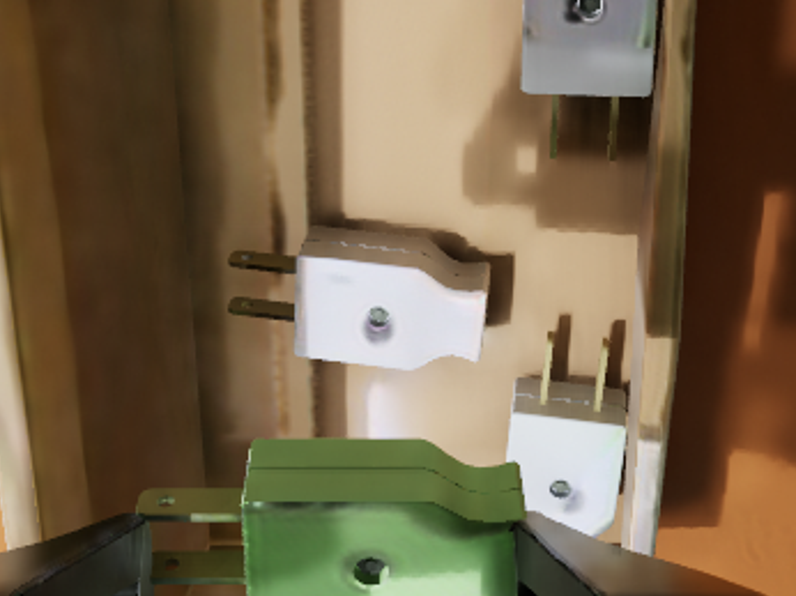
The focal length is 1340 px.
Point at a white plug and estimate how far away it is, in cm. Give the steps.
Position in the image: (481, 268)
Endpoints: (311, 226), (489, 269)
Size in the image = sqrt((489 - 311)^2 + (269 - 226)^2) = 183 px
Actual size ≈ 4.3 cm
Distance from the camera = focal length * actual size / size in the image = 1340 * 4.3 / 183 = 31.5 cm
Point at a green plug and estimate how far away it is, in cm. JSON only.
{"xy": [424, 528], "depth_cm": 20.4}
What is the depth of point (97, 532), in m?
0.19
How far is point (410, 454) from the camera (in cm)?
21.2
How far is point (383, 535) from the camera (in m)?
0.20
